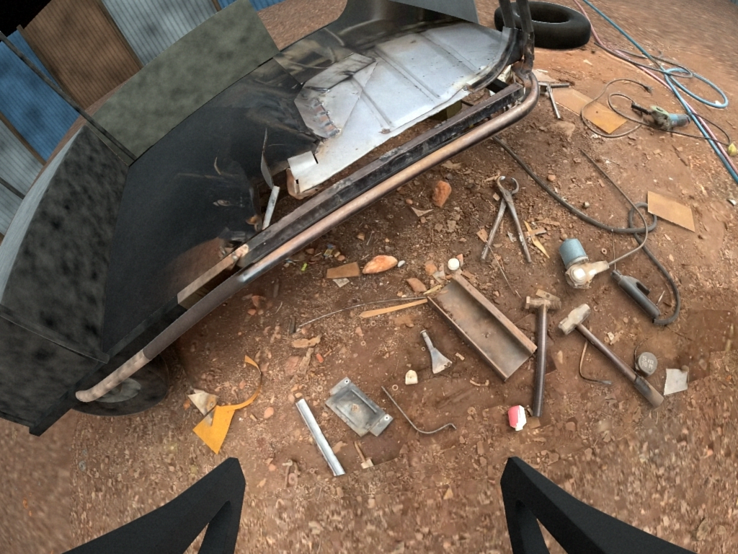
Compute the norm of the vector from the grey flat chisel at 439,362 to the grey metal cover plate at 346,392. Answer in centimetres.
27.2 cm
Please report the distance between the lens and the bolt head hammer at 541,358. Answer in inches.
33.1 in
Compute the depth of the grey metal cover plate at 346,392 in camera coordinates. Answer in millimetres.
949 mm
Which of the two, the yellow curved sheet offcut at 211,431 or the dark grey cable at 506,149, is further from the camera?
The dark grey cable
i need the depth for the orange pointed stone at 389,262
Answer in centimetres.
110.5 cm
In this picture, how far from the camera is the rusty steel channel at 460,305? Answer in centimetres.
99.7 cm
